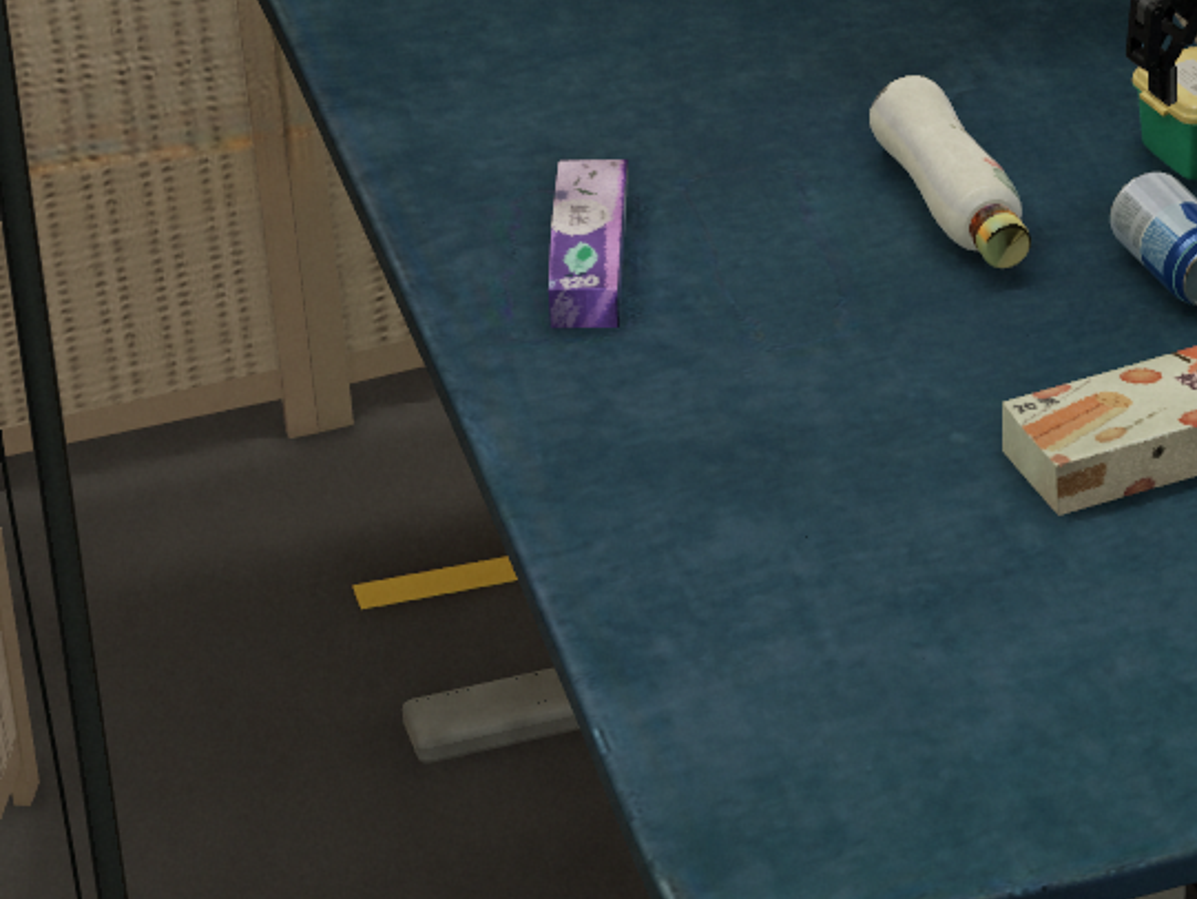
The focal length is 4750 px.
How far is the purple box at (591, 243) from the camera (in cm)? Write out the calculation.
Real span ≈ 5.5 cm
Endpoints: (551, 241), (623, 245)
Apparent span = √((623 − 551)² + (245 − 241)²) = 72 px
Distance from the camera = focal length × real span ÷ apparent span = 4750 × 5.5 ÷ 72 = 362.8 cm
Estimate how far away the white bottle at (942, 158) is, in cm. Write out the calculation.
Real span ≈ 5.5 cm
Endpoints: (913, 180), (970, 138)
Apparent span = √((970 − 913)² + (180 − 138)²) = 71 px
Distance from the camera = focal length × real span ÷ apparent span = 4750 × 5.5 ÷ 71 = 368.0 cm
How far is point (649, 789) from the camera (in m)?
3.111
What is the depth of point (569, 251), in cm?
359.4
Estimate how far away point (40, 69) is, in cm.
445.0
